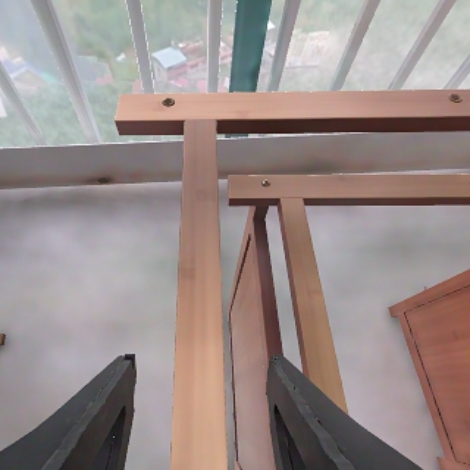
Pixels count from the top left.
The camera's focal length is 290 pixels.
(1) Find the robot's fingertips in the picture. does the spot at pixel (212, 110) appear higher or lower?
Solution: higher
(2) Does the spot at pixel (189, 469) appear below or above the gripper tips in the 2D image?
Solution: below
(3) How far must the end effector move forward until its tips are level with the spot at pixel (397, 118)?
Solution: approx. 82mm
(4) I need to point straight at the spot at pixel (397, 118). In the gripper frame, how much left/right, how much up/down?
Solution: 94mm to the right / 77mm up
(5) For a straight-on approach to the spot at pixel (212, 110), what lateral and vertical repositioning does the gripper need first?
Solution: 4mm to the right / 80mm up
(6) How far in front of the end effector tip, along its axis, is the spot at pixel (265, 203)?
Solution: approx. 125mm
